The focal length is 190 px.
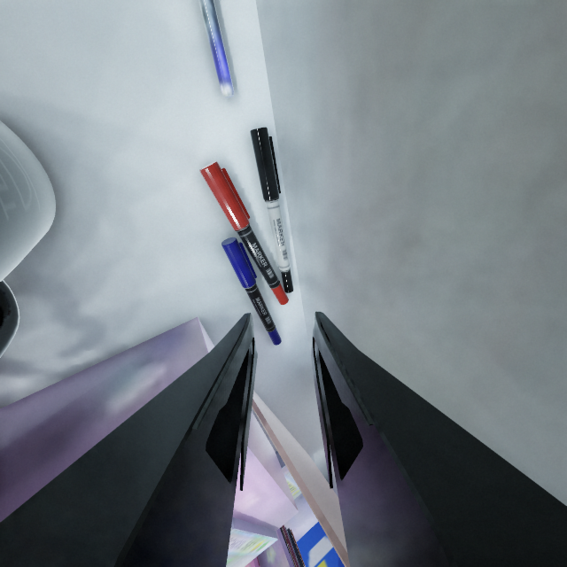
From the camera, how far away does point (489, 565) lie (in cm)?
2.2

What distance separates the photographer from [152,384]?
0.136m

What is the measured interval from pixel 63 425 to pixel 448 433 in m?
0.196

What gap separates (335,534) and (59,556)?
164 mm

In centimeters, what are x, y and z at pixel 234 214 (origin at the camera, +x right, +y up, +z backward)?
(-3.5, 4.9, -13.9)

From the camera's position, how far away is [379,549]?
3.9cm

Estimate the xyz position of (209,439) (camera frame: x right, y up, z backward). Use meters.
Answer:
(-0.027, -0.058, -0.071)

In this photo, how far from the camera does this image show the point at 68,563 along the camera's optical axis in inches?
0.88

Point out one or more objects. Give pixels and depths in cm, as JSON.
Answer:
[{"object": "pink rectangular slab", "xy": [297, 471], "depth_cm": 14.4}, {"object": "red black marker", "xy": [256, 254], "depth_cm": 16.3}, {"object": "pen", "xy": [211, 16], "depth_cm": 9.7}]

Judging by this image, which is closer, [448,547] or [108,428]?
[448,547]

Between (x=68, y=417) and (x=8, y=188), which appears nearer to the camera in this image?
(x=8, y=188)

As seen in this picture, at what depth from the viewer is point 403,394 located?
0.148ft

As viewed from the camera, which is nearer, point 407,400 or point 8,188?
point 407,400

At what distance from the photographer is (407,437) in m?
0.035

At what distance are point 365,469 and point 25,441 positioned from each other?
192 millimetres

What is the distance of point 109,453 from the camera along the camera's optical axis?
0.111 feet

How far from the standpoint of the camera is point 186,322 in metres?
0.173

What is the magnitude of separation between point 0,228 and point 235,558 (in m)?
0.391
